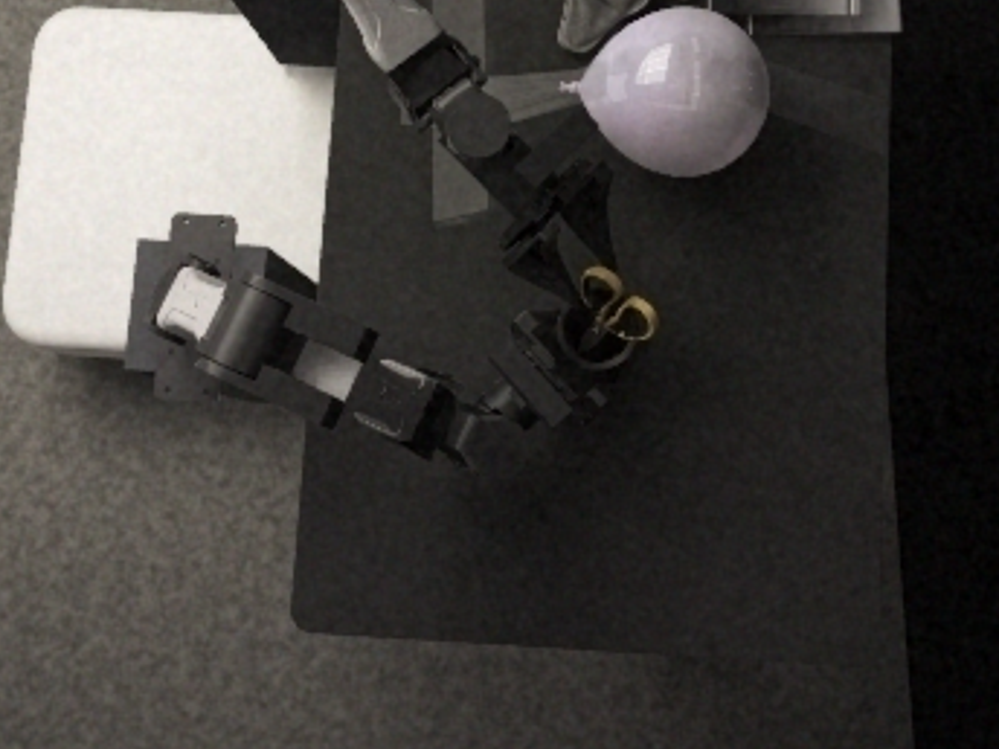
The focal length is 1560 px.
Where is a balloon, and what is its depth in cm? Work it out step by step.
Location: (660, 114)
Edges: (621, 30), (743, 152)
Apparent size = √((743 − 621)² + (152 − 30)²) = 173 px
Actual size ≈ 17.3 cm
Distance = focal length × actual size ÷ apparent size = 1560 × 17.3 ÷ 173 = 156.0 cm
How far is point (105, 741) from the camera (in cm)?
238.0
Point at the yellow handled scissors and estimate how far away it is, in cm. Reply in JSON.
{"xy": [596, 326], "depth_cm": 155.6}
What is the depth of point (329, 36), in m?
2.158
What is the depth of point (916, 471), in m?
2.399
